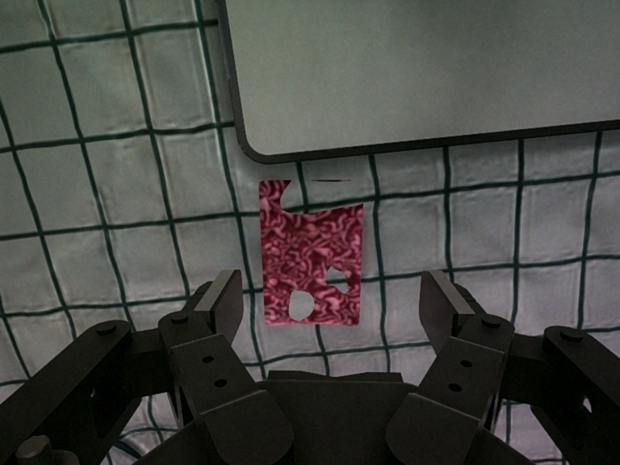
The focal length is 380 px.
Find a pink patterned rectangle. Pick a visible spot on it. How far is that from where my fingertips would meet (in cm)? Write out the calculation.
Where the fingertips would meet: at (330, 290), depth ≈ 15.5 cm
Pink patterned rectangle: at (310, 248), depth ≈ 21.5 cm
Forward = object depth − fingertip depth = 21.5 − 15.5 = 6.0 cm
Right of the fingertips ≈ -0.8 cm
Down from the fingertips ≈ -1.5 cm
Distance = √(forward² + right² + down²) = √(6.0² + (-0.8)² + (-1.5)²) = 6.2 cm
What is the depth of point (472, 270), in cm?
21.7
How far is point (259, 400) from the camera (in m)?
0.067
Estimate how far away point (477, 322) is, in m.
0.107
